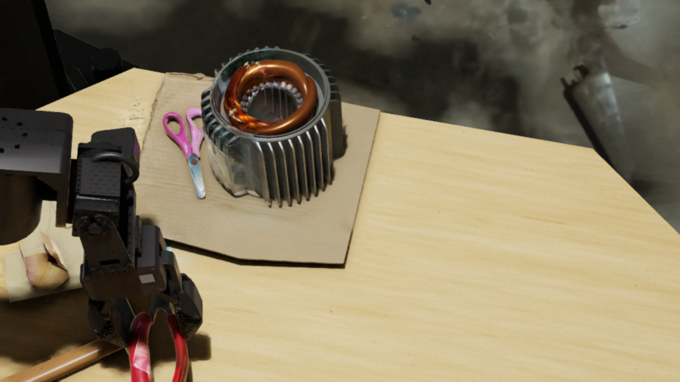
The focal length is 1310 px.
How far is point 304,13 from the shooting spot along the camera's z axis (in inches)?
108.40

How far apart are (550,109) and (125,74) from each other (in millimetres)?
1140

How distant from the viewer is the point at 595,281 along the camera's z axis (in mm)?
1550

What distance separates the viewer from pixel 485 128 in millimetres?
2591

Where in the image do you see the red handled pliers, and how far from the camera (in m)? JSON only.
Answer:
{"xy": [137, 355], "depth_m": 1.421}

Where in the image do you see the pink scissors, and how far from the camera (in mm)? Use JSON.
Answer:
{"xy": [192, 150], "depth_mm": 1624}

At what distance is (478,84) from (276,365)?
1.279 m

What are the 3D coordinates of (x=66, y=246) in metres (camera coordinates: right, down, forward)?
(-0.329, 0.067, 1.571)

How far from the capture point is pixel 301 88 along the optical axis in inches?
60.89

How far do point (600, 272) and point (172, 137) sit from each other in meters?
0.551

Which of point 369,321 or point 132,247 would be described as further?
point 369,321

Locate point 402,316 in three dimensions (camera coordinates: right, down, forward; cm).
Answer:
(7.3, 14.6, 152.5)

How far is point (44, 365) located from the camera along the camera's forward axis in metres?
1.468

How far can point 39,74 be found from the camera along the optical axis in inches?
79.23

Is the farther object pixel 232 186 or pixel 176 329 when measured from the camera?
pixel 232 186

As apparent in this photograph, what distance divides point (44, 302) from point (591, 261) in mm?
650

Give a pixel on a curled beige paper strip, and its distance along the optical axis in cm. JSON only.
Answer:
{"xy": [47, 279], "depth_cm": 154.3}

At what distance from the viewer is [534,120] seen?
259.8 cm

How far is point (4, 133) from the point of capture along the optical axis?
3.879 ft

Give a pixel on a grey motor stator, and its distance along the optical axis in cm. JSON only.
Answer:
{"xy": [279, 117], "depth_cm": 162.6}

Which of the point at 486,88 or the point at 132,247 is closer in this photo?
the point at 132,247
